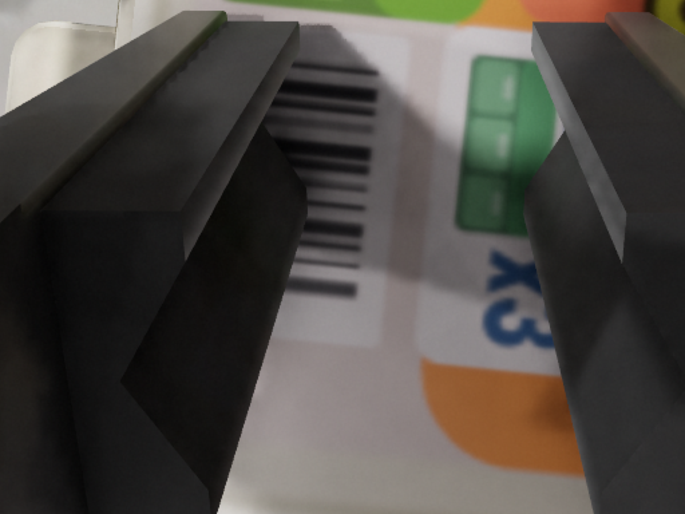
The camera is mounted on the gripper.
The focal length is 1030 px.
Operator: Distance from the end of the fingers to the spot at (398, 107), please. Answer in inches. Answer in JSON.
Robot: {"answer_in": 0.3}
